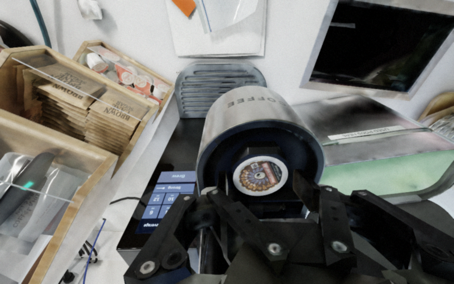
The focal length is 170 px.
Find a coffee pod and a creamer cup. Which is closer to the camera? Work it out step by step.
Coffee pod: at (274, 173), depth ≈ 15.7 cm
Creamer cup: at (92, 11), depth ≈ 30.1 cm
Compare the depths: 15.7 < 30.1
Closer to the camera: coffee pod
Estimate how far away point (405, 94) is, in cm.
41.7
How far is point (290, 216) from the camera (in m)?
0.196
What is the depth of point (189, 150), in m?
0.298
